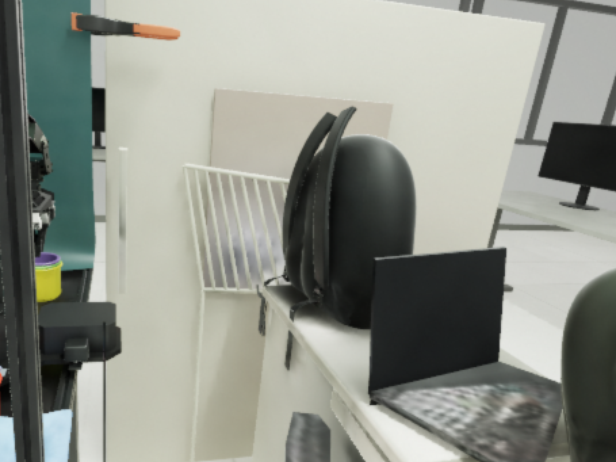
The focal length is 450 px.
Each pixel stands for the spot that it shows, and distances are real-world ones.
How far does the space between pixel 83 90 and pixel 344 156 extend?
0.58 m

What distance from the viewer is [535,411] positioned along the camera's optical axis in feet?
2.45

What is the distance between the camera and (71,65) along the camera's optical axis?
0.89 m

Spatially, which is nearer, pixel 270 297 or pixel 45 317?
pixel 45 317

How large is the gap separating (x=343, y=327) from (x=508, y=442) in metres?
0.38

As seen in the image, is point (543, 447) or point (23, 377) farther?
point (543, 447)

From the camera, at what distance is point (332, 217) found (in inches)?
37.53

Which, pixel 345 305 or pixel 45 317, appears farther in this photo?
pixel 345 305

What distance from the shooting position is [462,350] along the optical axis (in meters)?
0.83

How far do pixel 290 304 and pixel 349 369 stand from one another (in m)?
0.27

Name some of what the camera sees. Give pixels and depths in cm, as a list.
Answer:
- rucksack (366, 180): 91.4 cm
- laptop (440, 350): 80.0 cm

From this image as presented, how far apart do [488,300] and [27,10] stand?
1.04 metres

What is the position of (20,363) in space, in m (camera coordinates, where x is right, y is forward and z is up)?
(-0.227, 0.318, -0.106)

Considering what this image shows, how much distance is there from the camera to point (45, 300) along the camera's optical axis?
2.713 ft

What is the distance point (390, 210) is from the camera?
90.6cm

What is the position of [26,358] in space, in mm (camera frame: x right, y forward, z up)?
(-219, 313, -100)

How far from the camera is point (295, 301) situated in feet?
3.51

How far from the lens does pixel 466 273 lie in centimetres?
82.2
